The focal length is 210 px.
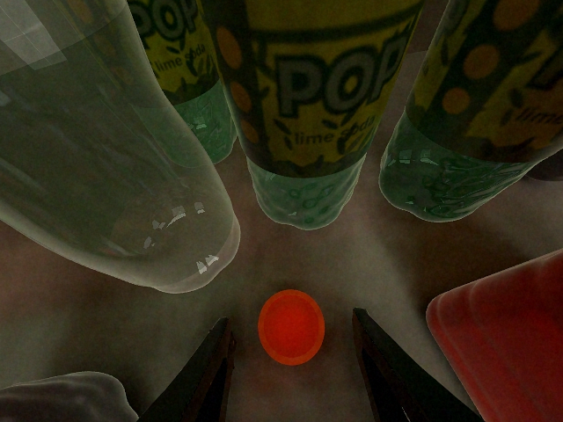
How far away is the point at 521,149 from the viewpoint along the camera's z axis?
7.8 cm

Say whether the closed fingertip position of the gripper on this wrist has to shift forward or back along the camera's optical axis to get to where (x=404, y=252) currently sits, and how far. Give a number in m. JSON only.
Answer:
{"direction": "forward", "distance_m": 0.032}

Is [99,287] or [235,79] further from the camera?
[99,287]

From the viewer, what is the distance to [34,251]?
0.475 ft

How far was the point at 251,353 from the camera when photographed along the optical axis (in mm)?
105

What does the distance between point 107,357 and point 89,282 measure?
4.8cm

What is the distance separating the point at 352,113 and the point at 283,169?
0.105ft

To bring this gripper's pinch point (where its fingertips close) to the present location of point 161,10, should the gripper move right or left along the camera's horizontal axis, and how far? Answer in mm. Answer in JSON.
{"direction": "left", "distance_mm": 58}

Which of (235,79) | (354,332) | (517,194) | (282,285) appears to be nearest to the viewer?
(235,79)

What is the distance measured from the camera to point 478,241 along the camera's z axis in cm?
12.7

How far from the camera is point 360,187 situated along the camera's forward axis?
0.505ft

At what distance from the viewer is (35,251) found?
145mm

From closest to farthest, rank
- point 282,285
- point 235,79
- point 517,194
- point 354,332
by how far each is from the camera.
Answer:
point 235,79 → point 354,332 → point 282,285 → point 517,194

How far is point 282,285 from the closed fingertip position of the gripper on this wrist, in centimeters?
2.8

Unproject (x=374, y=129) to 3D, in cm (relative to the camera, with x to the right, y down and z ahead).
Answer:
(3.6, -3.1, 8.1)

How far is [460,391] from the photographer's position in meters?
0.092

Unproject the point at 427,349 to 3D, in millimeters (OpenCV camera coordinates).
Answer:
(70, 66, 101)

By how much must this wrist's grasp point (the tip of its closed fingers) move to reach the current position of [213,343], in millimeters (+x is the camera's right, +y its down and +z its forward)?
(-29, -2, -18)

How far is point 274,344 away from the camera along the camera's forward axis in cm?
10.6

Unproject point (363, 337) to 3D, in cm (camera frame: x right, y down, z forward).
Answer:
(3.1, 4.7, 7.9)

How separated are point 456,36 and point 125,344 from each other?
0.645 feet

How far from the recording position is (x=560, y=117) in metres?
0.067

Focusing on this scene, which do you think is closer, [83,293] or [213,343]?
[213,343]

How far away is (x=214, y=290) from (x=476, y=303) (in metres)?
0.118

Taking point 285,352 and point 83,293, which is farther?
point 83,293

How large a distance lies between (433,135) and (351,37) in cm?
6.8

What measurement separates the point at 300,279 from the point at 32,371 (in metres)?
0.146
